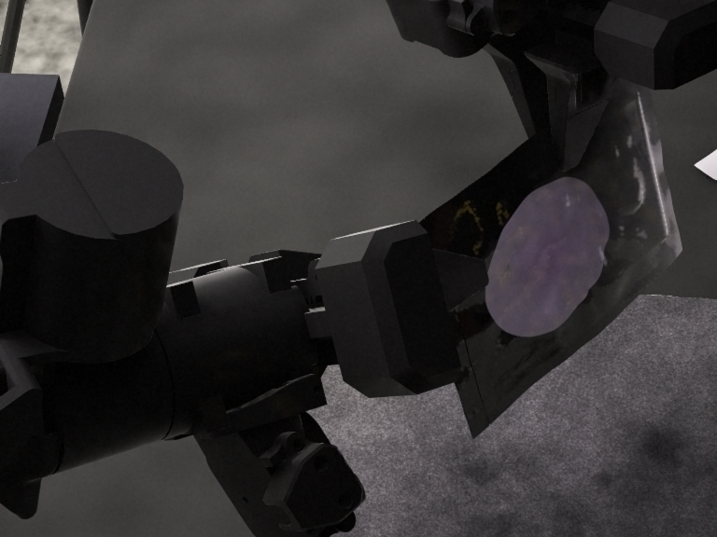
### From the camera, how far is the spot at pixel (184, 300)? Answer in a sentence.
The estimated depth of the spot at pixel (184, 300) from the camera is 73.9 cm.

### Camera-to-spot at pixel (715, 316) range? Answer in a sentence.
From the viewpoint of this photo, the spot at pixel (715, 316) is 104.9 cm away.

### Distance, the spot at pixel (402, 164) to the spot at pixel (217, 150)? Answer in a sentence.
Taking depth into account, the spot at pixel (402, 164) and the spot at pixel (217, 150) are 11.1 cm apart.

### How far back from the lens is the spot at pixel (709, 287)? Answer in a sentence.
Along the camera's viewing axis, the spot at pixel (709, 287) is 106.6 cm out.

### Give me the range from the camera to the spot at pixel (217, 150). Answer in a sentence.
The scene depth at the spot at pixel (217, 150) is 116.0 cm.

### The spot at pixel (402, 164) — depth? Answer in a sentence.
Seen from the camera, the spot at pixel (402, 164) lies at a depth of 114.3 cm.

